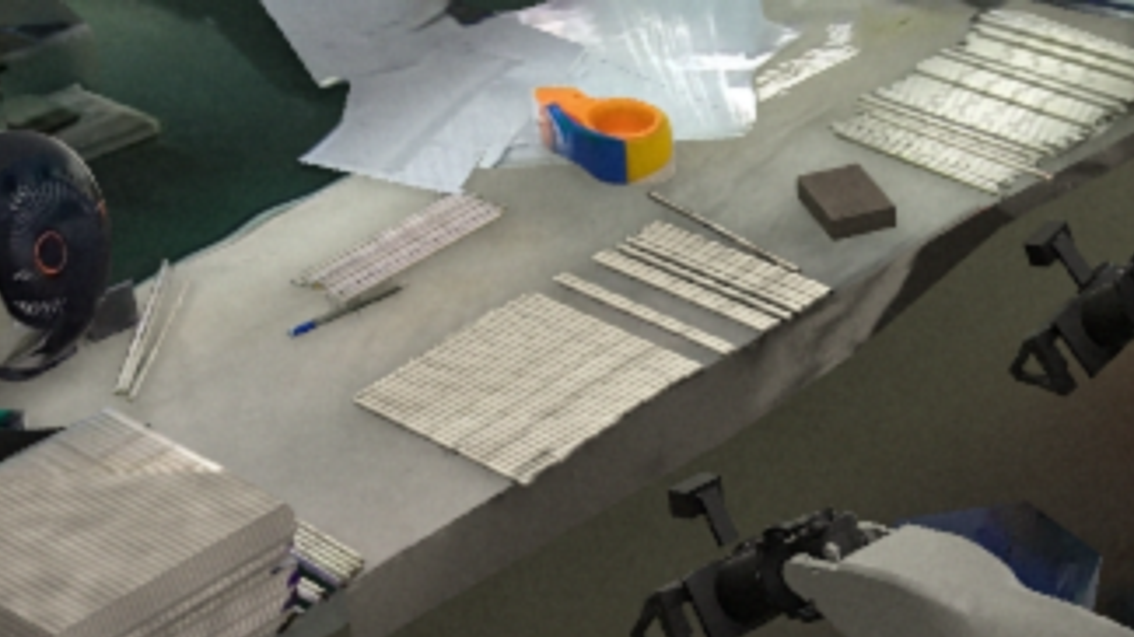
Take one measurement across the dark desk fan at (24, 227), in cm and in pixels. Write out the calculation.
True size ≈ 23.8 cm
Edges: (24, 130), (24, 381)
Size in pixels = 381 − 130 = 251 px
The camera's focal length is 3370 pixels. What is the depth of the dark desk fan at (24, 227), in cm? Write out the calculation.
Depth = focal length × true size ÷ size in pixels = 3370 × 23.8 ÷ 251 = 319.5 cm
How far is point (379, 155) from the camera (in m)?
3.542
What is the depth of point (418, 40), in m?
3.733
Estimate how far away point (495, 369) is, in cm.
319.4
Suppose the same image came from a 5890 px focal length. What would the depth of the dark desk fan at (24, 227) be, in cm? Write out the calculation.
Depth = focal length × true size ÷ size in pixels = 5890 × 23.8 ÷ 251 = 558.5 cm
